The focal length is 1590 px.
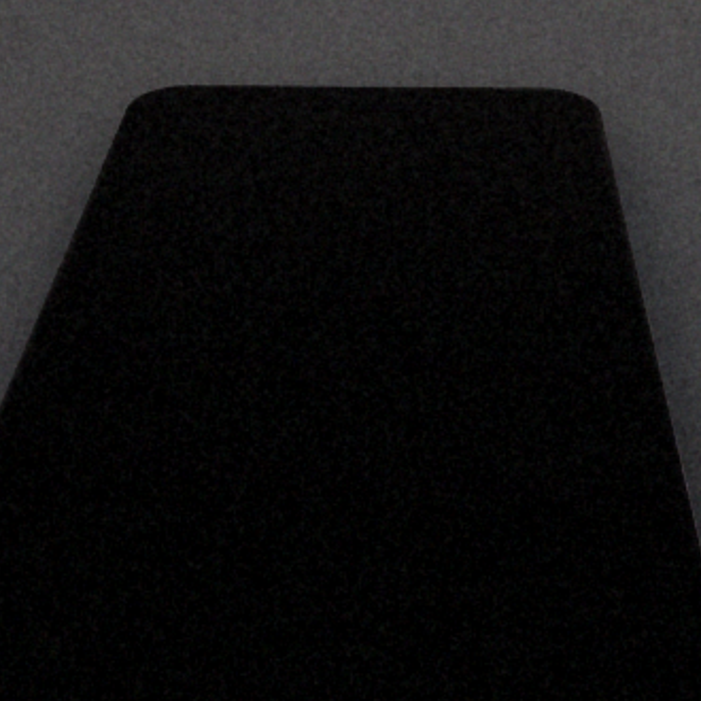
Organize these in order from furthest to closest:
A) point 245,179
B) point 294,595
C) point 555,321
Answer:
point 245,179 > point 555,321 > point 294,595

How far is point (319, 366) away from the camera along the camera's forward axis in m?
0.197

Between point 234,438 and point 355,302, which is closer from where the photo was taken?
point 234,438

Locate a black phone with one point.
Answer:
[351,425]

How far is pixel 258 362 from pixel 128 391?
0.66 inches

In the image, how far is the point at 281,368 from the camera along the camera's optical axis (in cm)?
19.6

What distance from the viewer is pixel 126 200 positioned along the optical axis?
0.237m

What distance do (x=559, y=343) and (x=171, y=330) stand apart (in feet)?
0.163

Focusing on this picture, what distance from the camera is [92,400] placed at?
0.626 ft

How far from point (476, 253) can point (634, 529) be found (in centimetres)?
6.4

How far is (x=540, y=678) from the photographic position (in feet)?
0.490

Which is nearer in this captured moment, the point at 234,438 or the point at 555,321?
the point at 234,438

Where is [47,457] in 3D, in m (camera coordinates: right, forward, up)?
(-0.034, 0.181, -0.012)

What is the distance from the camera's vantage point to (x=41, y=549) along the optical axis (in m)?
0.167

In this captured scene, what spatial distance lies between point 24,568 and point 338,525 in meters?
0.033

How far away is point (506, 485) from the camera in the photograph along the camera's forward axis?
175 millimetres

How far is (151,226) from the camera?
230 mm

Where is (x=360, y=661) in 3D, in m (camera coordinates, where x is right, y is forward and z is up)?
(0.001, 0.152, -0.030)
